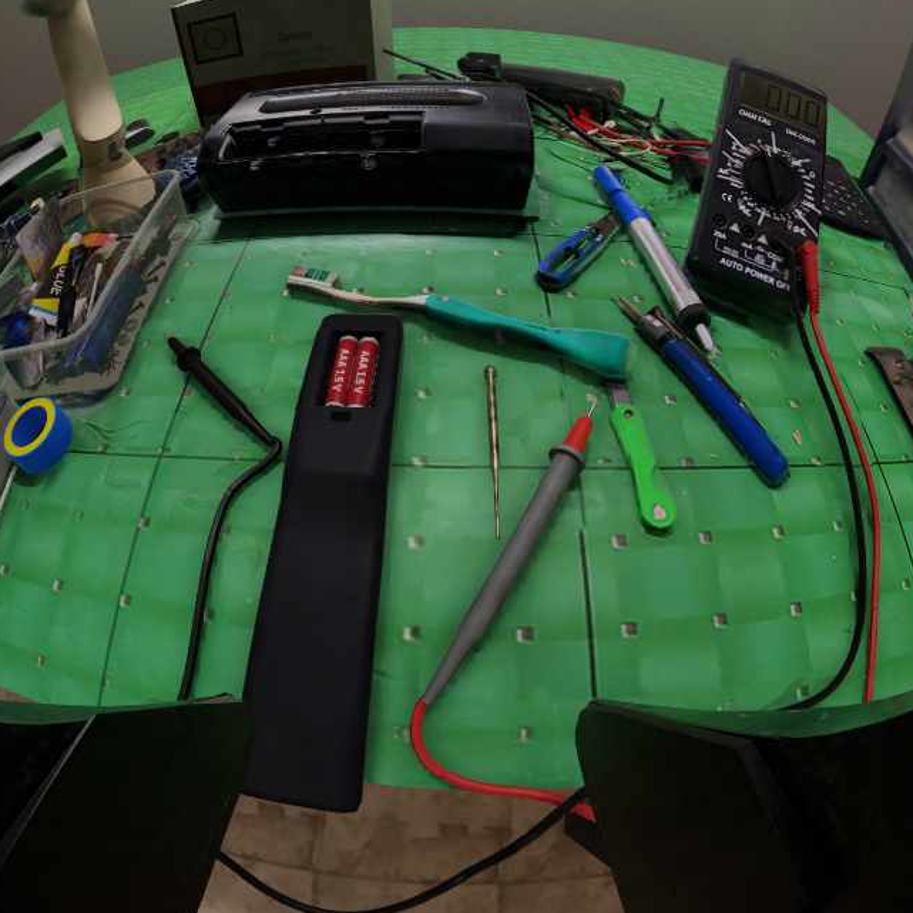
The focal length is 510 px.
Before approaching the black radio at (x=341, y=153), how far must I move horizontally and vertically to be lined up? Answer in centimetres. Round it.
left by 5, up by 16

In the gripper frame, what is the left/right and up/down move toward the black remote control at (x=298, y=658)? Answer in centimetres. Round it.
left by 4, down by 5

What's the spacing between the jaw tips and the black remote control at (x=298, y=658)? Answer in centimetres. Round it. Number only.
9

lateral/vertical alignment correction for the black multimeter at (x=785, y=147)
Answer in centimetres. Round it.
right by 25, up by 19

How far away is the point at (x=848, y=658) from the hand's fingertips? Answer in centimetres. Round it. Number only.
21

